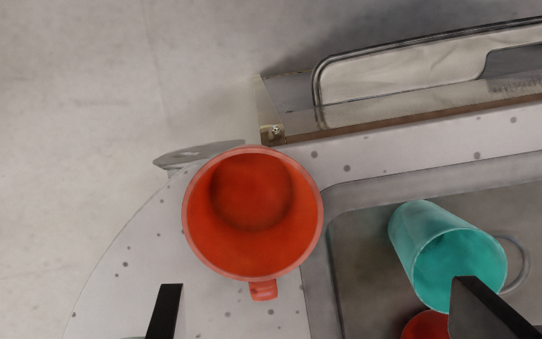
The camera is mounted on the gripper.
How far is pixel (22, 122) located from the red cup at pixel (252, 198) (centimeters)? 67.6
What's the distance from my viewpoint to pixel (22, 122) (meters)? 0.779
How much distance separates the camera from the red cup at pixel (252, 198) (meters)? 0.240
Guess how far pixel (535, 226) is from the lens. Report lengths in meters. 0.326
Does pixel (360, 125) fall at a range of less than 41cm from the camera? yes
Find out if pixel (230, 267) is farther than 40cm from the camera no
